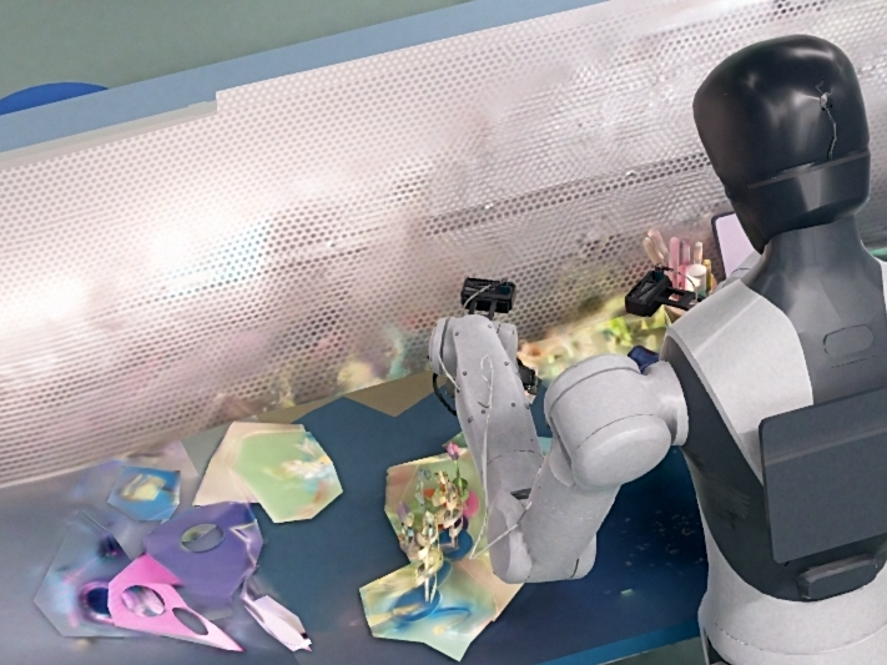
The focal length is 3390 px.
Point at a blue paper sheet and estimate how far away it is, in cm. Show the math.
Position in the image: (135, 487)
Opposite edges: (111, 491), (179, 497)
Size in the image = √((179 - 111)² + (497 - 491)²) = 68 px
Real size ≈ 9.2 cm
Distance from the camera = focal length × real size / size in the image = 3390 × 9.2 / 68 = 458.6 cm
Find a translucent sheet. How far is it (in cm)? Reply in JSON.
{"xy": [96, 562], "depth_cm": 438.9}
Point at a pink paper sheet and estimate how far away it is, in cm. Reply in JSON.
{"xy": [121, 618], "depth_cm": 430.8}
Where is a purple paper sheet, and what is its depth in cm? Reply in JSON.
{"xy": [211, 584], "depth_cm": 434.7}
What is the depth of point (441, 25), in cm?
520.2
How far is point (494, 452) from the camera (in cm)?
410.9
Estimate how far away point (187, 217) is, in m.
4.33
